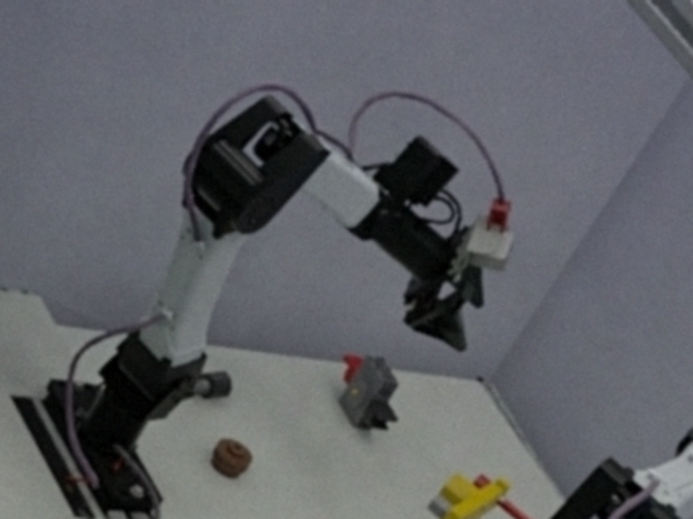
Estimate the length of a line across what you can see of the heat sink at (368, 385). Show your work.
Physical size ≈ 9.4 cm
Endpoints: (368, 355), (368, 430)
Size in the image = 430 - 355 = 75 px
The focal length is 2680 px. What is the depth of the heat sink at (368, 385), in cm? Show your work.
Depth = focal length × physical size / size in the image = 2680 × 9.4 / 75 = 335.9 cm
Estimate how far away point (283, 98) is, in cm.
312.9
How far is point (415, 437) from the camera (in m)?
3.368
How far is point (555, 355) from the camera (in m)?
3.547
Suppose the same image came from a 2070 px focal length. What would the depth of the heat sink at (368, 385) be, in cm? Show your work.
Depth = focal length × physical size / size in the image = 2070 × 9.4 / 75 = 259.4 cm
